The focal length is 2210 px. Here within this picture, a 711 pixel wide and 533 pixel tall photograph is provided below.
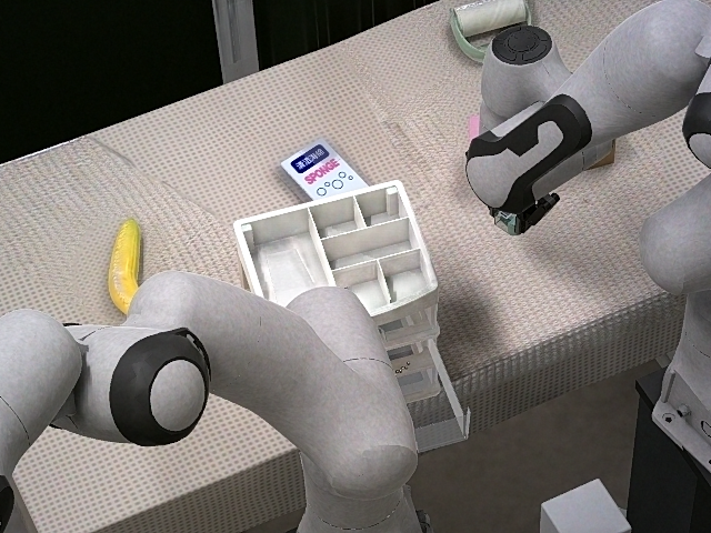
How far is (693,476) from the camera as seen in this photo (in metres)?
2.737

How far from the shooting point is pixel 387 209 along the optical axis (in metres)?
2.702

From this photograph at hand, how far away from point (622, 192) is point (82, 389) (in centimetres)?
110.2

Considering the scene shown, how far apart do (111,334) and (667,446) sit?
0.946 meters

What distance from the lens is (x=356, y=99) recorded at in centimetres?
308.1

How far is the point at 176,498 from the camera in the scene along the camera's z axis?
2.693 meters

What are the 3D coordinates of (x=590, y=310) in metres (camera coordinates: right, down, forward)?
(0.302, 0.056, 2.841)

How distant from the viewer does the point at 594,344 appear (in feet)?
9.413

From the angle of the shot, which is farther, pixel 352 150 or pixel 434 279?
pixel 352 150

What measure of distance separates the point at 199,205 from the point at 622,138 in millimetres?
585

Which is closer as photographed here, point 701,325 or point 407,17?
point 701,325

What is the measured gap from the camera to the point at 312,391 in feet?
7.362

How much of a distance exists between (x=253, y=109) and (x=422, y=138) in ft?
0.793

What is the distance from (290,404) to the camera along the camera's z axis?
2243 millimetres

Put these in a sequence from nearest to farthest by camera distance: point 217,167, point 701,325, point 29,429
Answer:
point 29,429 < point 701,325 < point 217,167

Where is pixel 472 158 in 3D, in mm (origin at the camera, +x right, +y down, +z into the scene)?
(132, -122, 2494)

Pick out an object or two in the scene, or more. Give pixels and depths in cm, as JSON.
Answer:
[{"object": "green lint roller", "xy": [488, 12], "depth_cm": 311.9}, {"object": "yellow banana", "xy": [120, 290], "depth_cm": 284.7}]

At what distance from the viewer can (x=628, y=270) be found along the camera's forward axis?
287.8cm
